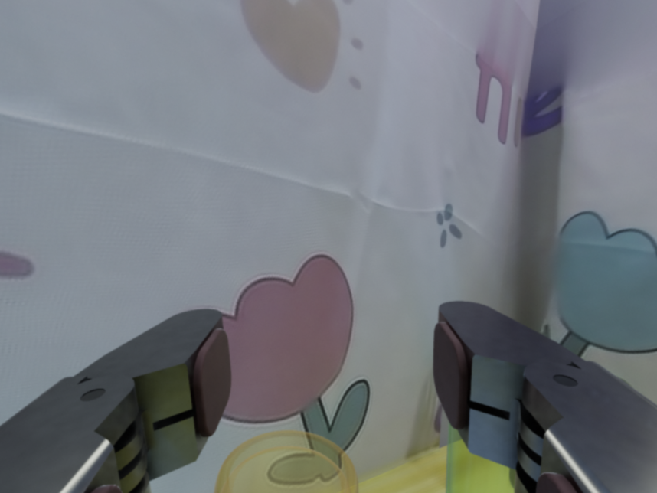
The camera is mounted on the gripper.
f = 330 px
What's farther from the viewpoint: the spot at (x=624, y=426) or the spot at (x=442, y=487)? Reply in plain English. The spot at (x=442, y=487), it's more distant.
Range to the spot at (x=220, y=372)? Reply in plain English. I'd estimate 12 cm.
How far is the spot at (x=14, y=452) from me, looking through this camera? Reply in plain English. 6 cm.
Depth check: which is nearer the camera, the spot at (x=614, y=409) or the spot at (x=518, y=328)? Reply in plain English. The spot at (x=614, y=409) is closer.
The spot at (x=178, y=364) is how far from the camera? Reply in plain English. 10 cm, roughly.
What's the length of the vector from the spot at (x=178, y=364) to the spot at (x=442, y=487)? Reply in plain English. Straight line: 36 cm.
